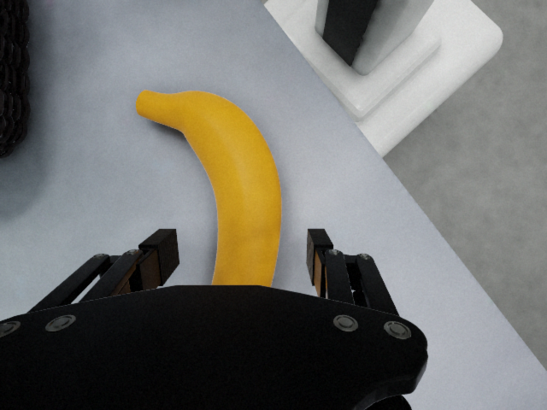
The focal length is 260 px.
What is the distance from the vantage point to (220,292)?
0.07 metres

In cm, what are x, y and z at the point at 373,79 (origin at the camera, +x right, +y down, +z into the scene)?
(22.3, -28.0, 57.5)

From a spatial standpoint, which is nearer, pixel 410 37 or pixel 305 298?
pixel 305 298

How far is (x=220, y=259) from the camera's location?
0.15m

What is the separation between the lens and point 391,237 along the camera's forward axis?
17.1 cm

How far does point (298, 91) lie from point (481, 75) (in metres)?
1.06

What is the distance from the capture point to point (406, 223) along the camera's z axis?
171 mm

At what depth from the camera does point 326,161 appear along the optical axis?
0.575 ft

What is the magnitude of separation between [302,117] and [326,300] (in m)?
0.14

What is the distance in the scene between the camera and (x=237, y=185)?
0.14 meters

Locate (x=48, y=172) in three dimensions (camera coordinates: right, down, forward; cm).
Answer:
(-16.6, -2.4, 18.9)

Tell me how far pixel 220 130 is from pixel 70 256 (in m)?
0.15

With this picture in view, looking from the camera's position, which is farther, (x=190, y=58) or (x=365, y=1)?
(x=365, y=1)

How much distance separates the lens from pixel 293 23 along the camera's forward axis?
590 mm

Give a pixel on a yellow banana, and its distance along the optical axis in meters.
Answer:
(238,145), 0.145 meters

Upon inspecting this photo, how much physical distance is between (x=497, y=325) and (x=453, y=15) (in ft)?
2.41

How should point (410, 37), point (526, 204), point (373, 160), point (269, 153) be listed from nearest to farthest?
point (269, 153) → point (373, 160) → point (410, 37) → point (526, 204)

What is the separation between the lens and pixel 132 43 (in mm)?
187
